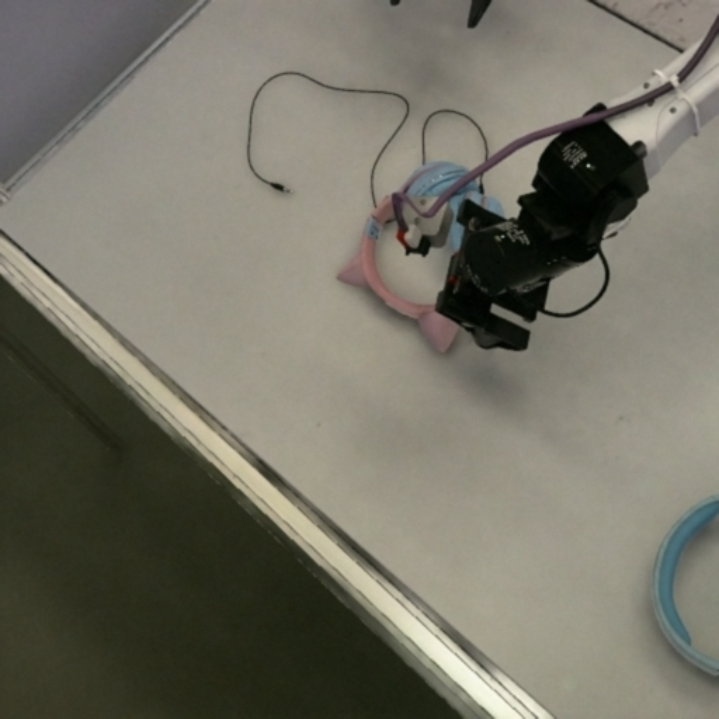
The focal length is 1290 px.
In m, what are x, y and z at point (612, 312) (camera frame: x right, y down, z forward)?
(0.281, -0.052, 1.426)

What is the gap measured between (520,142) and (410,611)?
0.531 metres

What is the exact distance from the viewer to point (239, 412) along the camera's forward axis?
1476 millimetres

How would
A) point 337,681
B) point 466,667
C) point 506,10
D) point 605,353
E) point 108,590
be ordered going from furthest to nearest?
point 108,590 > point 337,681 > point 506,10 > point 605,353 > point 466,667

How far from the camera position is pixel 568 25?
160.6 cm

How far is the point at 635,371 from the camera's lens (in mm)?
1391

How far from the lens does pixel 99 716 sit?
215.5cm

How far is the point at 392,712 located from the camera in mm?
2051

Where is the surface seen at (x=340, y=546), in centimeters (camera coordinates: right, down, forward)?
(-2.1, 20.3, 139.3)

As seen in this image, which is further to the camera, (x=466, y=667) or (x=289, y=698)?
(x=289, y=698)

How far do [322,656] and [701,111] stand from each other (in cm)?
130.1

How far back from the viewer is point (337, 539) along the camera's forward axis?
1.406 metres

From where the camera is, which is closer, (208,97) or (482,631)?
(482,631)

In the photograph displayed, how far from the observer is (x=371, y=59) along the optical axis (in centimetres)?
165.2

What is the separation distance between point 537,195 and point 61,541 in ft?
4.801

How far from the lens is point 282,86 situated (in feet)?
5.463

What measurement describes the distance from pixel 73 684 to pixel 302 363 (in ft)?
3.238
